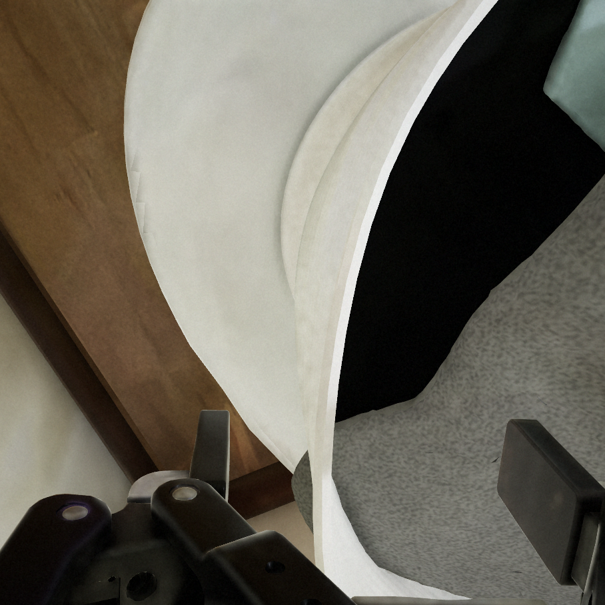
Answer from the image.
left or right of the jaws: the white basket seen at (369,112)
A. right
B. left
A
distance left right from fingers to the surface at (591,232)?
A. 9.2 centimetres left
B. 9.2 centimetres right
B
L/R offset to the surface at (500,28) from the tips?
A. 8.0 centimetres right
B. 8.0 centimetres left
A
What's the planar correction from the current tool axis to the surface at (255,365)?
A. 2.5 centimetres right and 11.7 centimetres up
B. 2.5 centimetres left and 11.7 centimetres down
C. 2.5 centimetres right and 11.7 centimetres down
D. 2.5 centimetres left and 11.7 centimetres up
B
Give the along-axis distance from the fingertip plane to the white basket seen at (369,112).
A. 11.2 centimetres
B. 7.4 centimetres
B
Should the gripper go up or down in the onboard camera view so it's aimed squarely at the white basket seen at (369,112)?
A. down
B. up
B
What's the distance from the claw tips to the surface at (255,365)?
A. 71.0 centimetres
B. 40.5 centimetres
B
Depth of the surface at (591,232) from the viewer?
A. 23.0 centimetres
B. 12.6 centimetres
A
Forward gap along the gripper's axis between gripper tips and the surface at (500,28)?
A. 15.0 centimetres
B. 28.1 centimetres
A
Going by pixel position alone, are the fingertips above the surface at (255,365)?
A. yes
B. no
B
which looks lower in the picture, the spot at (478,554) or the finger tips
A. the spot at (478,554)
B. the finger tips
A
